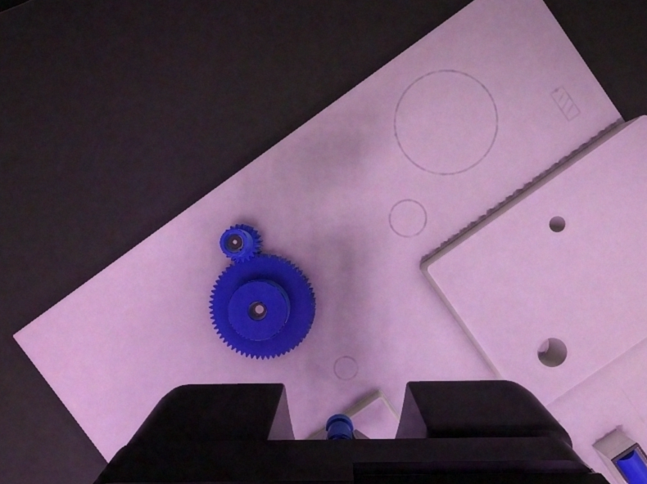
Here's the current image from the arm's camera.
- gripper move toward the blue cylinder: Right 16.6 cm, down 3.5 cm and forward 1.3 cm
